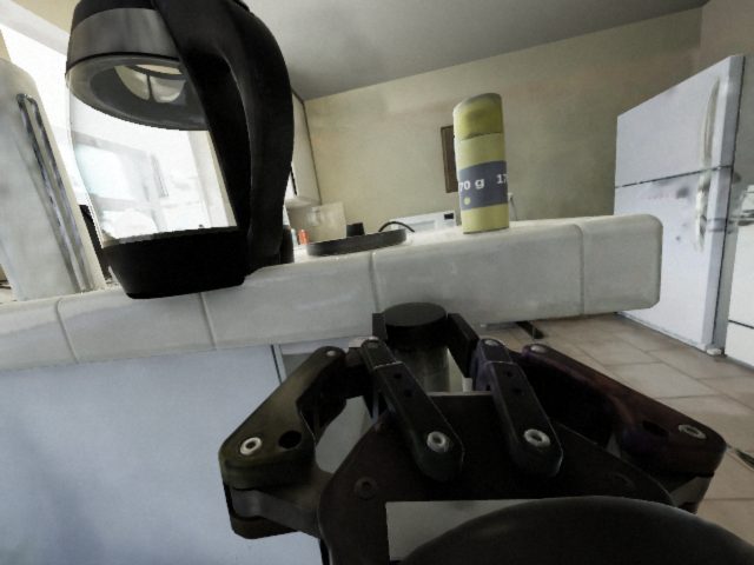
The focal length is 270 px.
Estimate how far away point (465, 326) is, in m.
0.145
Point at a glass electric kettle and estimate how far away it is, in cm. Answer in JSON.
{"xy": [180, 114], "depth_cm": 19.1}
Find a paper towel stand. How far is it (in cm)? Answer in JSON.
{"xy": [64, 230], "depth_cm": 33.0}
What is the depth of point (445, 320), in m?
0.163
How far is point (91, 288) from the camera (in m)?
0.363
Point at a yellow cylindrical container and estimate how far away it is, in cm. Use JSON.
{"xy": [474, 167], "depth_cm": 30.3}
